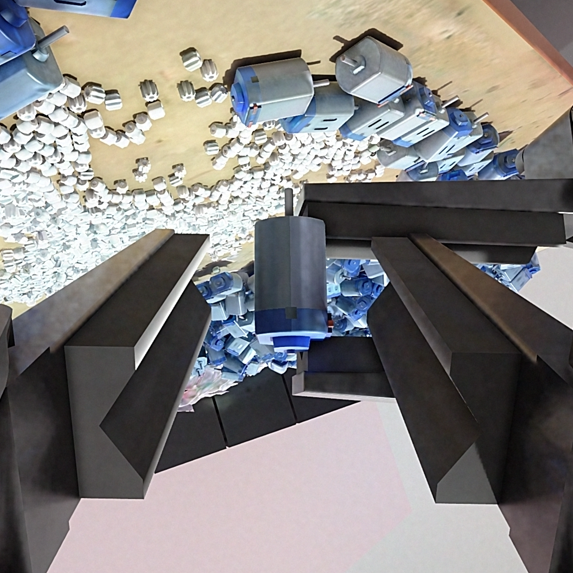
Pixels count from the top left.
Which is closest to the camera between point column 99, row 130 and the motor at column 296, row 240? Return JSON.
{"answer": "motor at column 296, row 240"}
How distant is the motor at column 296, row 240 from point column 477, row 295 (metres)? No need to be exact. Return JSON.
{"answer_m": 0.04}
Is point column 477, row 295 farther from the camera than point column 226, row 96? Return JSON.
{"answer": false}
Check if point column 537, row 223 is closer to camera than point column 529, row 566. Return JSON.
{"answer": false}
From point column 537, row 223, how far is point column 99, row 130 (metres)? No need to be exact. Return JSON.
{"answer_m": 0.14}
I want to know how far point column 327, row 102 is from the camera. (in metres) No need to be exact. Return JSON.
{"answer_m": 0.21}
